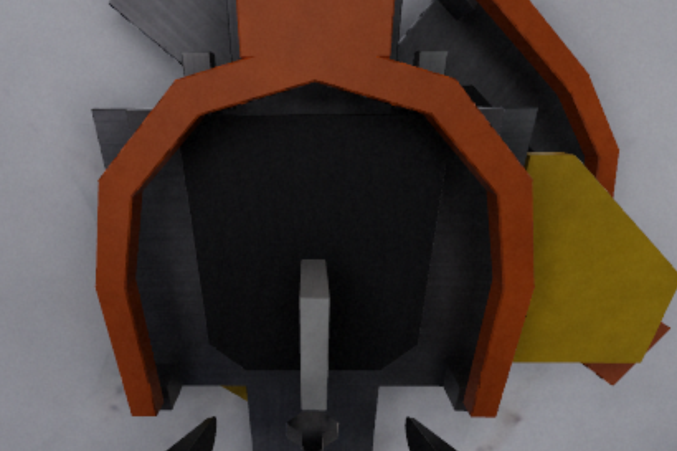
teleop check: sideways distance from claw to the surface at <651, 81>? Maybe 0.102 m right.
Is the surface at <311, 433> at a distance of less than 0.068 m from the tips of the gripper fingers? Yes or no? yes
vertical gripper-frame offset to the surface at <651, 81>? I'd say 0.096 m up.
Give me the in-plane correction for aiming the gripper at the surface at <27, 438>. About 0.088 m left and 0.013 m down.
